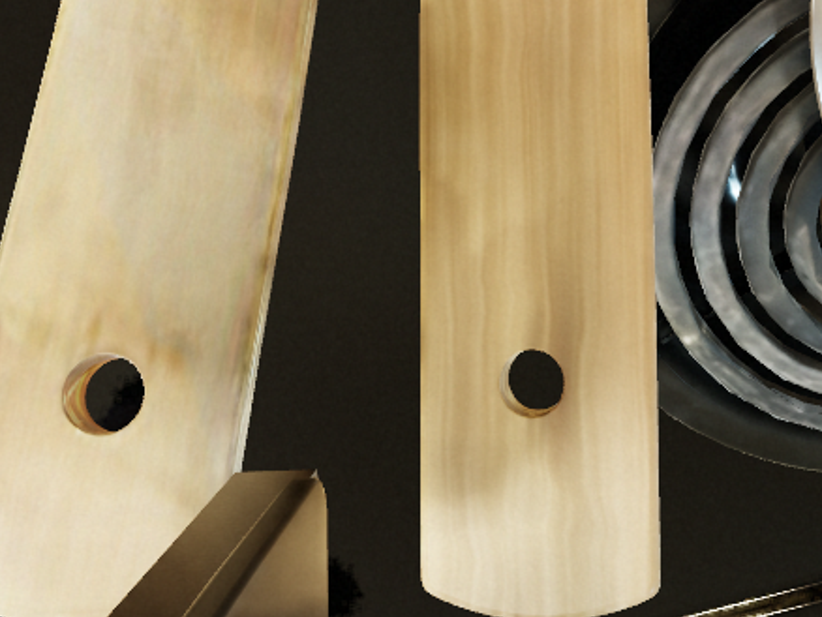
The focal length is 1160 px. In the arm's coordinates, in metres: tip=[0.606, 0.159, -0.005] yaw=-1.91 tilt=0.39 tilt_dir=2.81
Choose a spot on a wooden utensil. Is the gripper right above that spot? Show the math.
Wooden utensil: pixel (520, 102)
Going straight down, the gripper lands at: (589, 338)
Gap right in the image ~ -0.006 m
Gap up in the image ~ 0.021 m
Image right, in the arm's axes = (cos(yaw), sin(yaw)) = (cos(-1.91), sin(-1.91)) = (-0.333, -0.943)
Image up, in the arm's axes = (-sin(yaw), cos(yaw)) = (0.943, -0.333)
Move = gap right * image right + gap up * image up = -0.006 * (-0.333, -0.943) + 0.021 * (0.943, -0.333) = (0.022, -0.001) m
New position = tip + move = (0.606, 0.159) + (0.022, -0.001) = (0.628, 0.158) m
Length of the move = sqrt(0.022**2 + (-0.001)**2) = 0.022 m
Lined up (within 0.02 m)? 0.022 >= 0.02, so no
